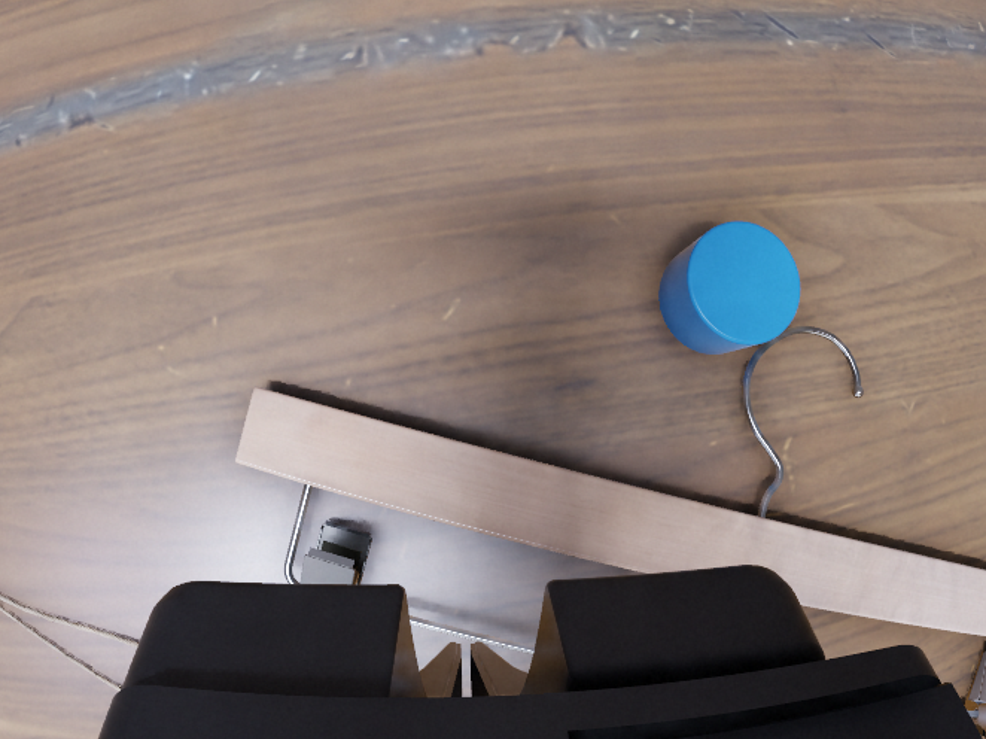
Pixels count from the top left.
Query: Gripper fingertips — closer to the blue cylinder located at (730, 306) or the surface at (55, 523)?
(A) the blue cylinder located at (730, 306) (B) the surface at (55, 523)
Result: (A) the blue cylinder located at (730, 306)
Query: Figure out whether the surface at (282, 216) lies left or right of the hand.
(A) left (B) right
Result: (A) left
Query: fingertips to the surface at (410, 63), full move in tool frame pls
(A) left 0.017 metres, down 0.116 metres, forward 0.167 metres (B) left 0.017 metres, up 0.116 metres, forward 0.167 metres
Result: (B) left 0.017 metres, up 0.116 metres, forward 0.167 metres
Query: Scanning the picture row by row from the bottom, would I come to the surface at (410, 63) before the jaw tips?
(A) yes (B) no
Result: (B) no
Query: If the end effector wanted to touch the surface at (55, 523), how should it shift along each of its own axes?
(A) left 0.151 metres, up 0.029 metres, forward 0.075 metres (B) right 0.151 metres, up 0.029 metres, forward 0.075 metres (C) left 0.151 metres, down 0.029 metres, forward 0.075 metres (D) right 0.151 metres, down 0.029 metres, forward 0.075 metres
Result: (C) left 0.151 metres, down 0.029 metres, forward 0.075 metres
